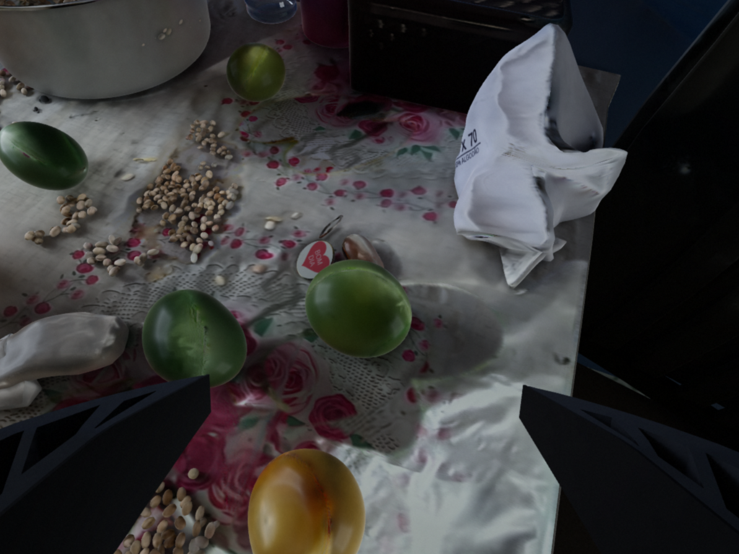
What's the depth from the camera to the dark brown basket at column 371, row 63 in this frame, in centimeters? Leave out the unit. 45.4
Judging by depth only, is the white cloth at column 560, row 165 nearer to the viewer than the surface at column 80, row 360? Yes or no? No.
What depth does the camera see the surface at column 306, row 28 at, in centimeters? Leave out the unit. 53.2
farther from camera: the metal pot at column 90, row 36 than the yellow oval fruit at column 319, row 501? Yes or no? Yes.
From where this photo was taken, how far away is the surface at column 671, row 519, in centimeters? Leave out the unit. 6.5
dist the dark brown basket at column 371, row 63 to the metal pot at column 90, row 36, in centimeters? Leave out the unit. 29.1
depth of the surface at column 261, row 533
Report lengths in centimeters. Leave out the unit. 21.8
